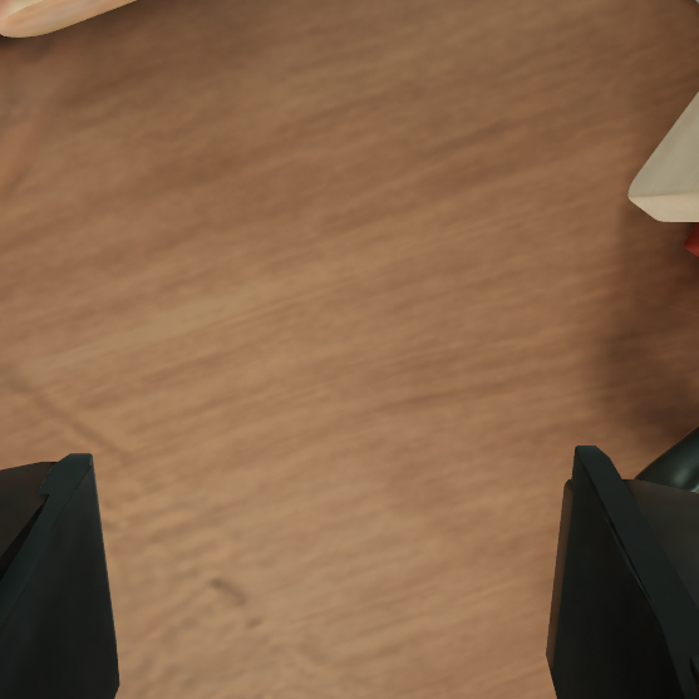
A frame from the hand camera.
how far away is the surface at [152, 537] from the camera in this shot
Answer:
19.5 cm
how far away is the surface at [339, 196] from the camera in this shot
Answer:
18.6 cm
how far away is the surface at [121, 321] from the camera in this shot
Answer:
18.8 cm
how far away is the surface at [510, 523] from the camera in this shot
Answer:
19.7 cm
how far away is the surface at [508, 635] from the camera in this shot
Answer:
20.0 cm
